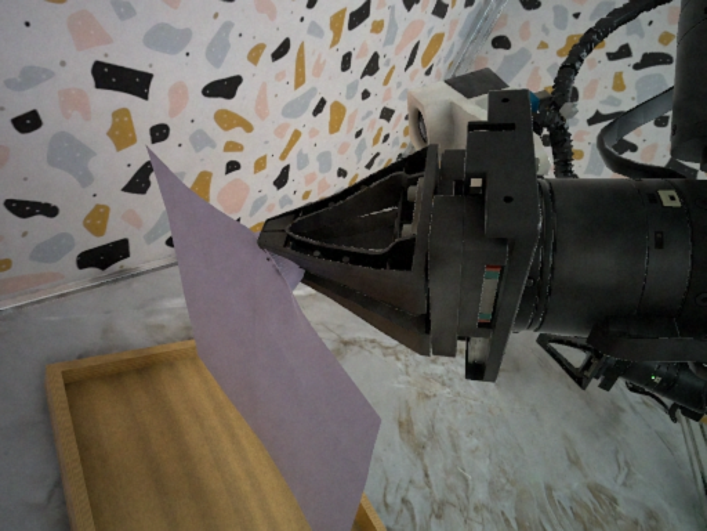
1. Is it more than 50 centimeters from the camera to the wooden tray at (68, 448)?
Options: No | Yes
No
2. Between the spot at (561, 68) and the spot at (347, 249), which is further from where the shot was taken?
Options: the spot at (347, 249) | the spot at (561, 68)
the spot at (561, 68)
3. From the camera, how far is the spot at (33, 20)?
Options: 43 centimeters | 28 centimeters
28 centimeters
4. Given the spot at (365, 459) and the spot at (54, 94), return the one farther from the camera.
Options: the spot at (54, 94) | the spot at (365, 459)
the spot at (54, 94)
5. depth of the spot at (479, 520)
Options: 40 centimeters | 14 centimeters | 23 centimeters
40 centimeters
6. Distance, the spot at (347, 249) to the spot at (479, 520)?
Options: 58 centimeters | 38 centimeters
38 centimeters
